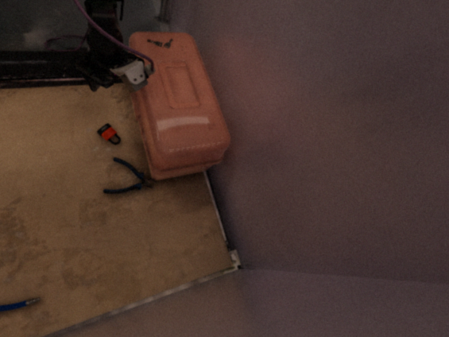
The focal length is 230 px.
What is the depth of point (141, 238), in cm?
65.5
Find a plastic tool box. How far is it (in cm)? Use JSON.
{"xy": [168, 114], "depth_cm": 58.5}
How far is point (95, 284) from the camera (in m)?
0.586
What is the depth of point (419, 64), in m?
0.262
